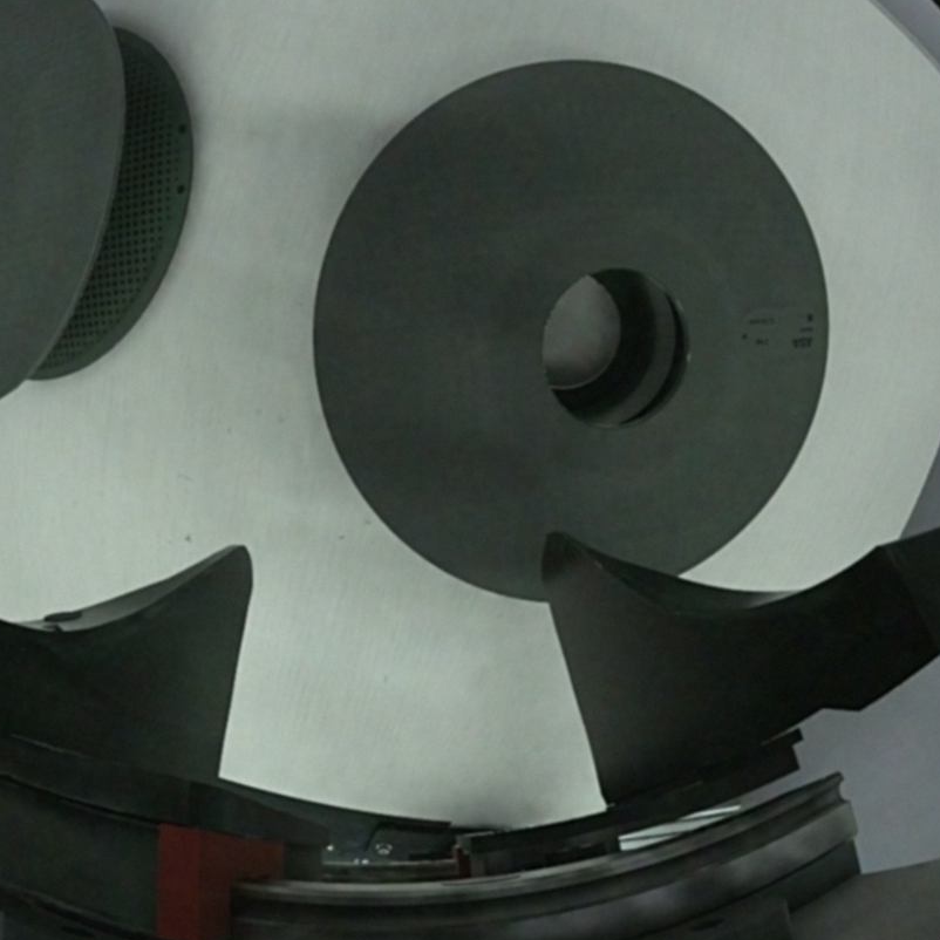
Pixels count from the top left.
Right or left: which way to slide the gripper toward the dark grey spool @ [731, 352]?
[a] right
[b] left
a

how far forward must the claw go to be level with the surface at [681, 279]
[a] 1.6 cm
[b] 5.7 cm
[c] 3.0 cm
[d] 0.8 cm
b

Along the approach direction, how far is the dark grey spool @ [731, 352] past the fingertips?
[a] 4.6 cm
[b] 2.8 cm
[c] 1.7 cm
a

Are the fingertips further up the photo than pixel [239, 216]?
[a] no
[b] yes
a

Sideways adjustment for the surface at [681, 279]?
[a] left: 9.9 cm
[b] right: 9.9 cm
b

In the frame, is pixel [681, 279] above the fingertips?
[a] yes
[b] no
a

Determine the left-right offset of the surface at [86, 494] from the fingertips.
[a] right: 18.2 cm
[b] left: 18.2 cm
b

